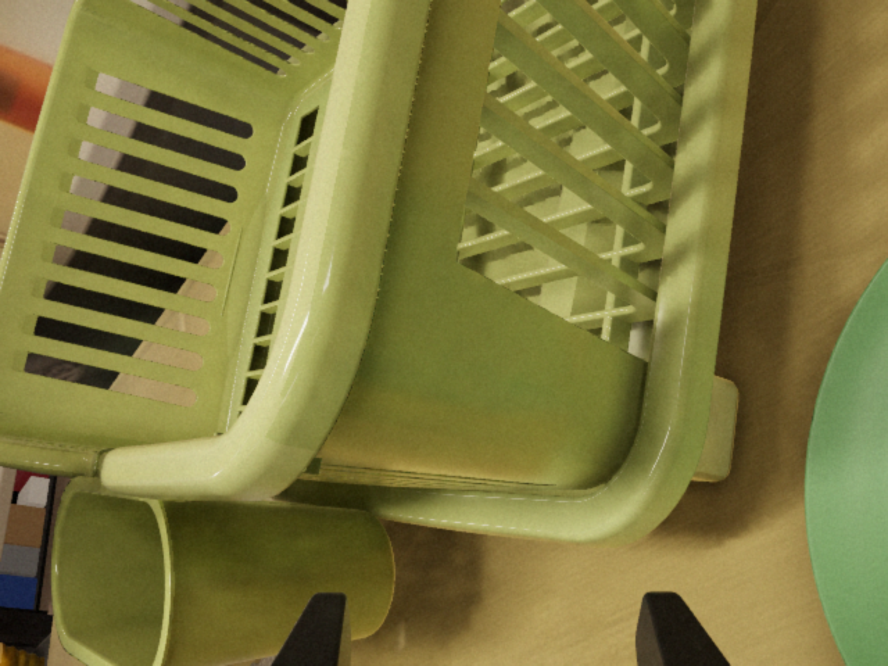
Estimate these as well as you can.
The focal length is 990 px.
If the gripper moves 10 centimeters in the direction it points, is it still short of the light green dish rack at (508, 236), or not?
Yes
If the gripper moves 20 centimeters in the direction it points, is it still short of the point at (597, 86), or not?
Yes
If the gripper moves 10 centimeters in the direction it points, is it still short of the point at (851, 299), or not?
Yes
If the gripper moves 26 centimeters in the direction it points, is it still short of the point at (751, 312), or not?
No
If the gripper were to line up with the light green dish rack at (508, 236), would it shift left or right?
Right
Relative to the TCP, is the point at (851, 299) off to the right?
Yes
